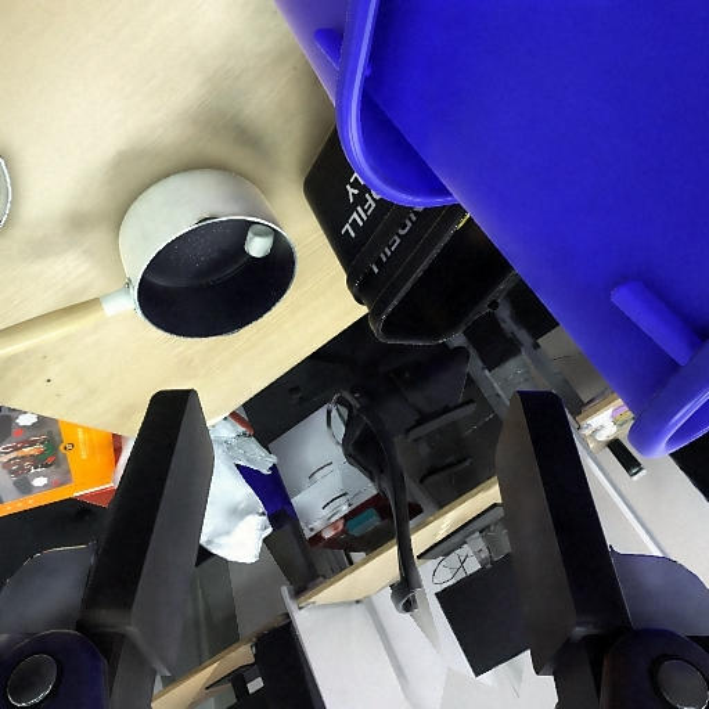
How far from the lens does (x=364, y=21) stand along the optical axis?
0.568ft

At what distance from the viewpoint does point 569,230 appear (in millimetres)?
147

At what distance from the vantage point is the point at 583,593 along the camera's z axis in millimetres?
68

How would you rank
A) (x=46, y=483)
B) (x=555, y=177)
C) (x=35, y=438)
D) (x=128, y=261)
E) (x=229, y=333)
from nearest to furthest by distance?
(x=555, y=177) → (x=128, y=261) → (x=229, y=333) → (x=35, y=438) → (x=46, y=483)

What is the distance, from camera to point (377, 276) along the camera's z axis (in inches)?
19.67

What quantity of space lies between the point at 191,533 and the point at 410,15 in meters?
0.171

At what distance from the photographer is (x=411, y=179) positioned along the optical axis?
252 mm

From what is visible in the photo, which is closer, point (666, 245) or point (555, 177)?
point (666, 245)

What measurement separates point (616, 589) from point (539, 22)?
0.131 m

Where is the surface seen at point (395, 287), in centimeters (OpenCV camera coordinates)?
(3.4, -5.7, 47.5)

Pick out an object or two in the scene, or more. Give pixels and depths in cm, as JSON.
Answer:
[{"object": "white pot", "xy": [171, 288], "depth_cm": 63.6}, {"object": "white marshmallow", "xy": [258, 248], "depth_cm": 62.2}]

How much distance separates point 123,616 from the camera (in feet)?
0.215

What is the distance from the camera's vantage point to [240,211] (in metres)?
0.514

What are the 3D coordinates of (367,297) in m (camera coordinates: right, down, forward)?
(0.012, -0.052, 0.510)

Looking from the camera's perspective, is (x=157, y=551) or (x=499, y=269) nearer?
(x=157, y=551)

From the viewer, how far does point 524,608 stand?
8.6 cm

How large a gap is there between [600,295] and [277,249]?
51.0 centimetres

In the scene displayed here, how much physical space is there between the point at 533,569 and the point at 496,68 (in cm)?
13.3
